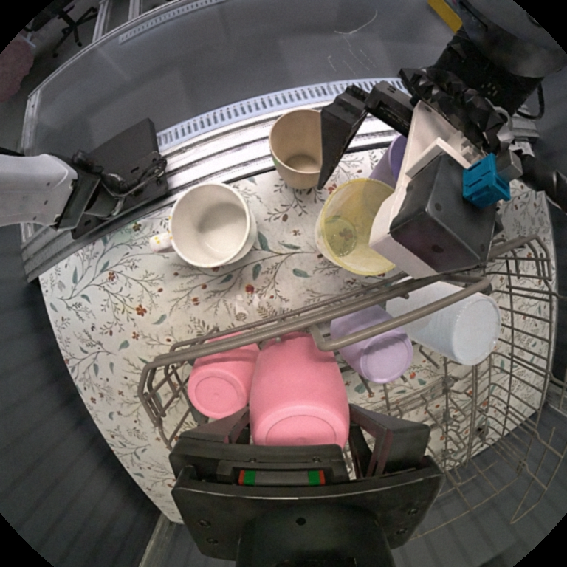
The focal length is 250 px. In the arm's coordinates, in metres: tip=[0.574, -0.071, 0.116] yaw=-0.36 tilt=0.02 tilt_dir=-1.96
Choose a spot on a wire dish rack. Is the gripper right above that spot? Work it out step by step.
Wire dish rack: at (215, 348)
Spot straight below the gripper: (292, 342)
Error right in the picture ≈ -0.065 m
Error up in the picture ≈ 0.037 m, after correcting for the viewing angle (in raw pixels, the point is below the landing spot)
Picture right, in the arm's axes = (cos(yaw), sin(yaw)) = (cos(-0.36), sin(-0.36)) = (0.936, -0.352)
Picture up, in the arm's axes = (-sin(yaw), cos(yaw)) = (0.352, 0.936)
Move = error right * picture right + error up * picture up = -0.065 * (0.936, -0.352) + 0.037 * (0.352, 0.936) = (-0.048, 0.058) m
Goal = tip + move = (0.574, -0.071) + (-0.048, 0.058) = (0.526, -0.013) m
Length of the move = sqrt((-0.048)^2 + 0.058^2) = 0.075 m
Lined up (within 0.02 m)? 0.075 >= 0.02, so no
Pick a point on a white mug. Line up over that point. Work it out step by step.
White mug: at (201, 219)
Spot straight below the gripper: (292, 342)
Error right in the picture ≈ -0.123 m
Error up in the picture ≈ 0.161 m
Picture right, in the arm's axes = (cos(yaw), sin(yaw)) = (cos(-0.36), sin(-0.36)) = (0.936, -0.352)
Picture up, in the arm's axes = (-sin(yaw), cos(yaw)) = (0.352, 0.936)
Move = error right * picture right + error up * picture up = -0.123 * (0.936, -0.352) + 0.161 * (0.352, 0.936) = (-0.058, 0.194) m
Goal = tip + move = (0.574, -0.071) + (-0.058, 0.194) = (0.516, 0.123) m
Length of the move = sqrt((-0.058)^2 + 0.194^2) = 0.202 m
Lined up already (within 0.02 m)? 0.202 >= 0.02, so no
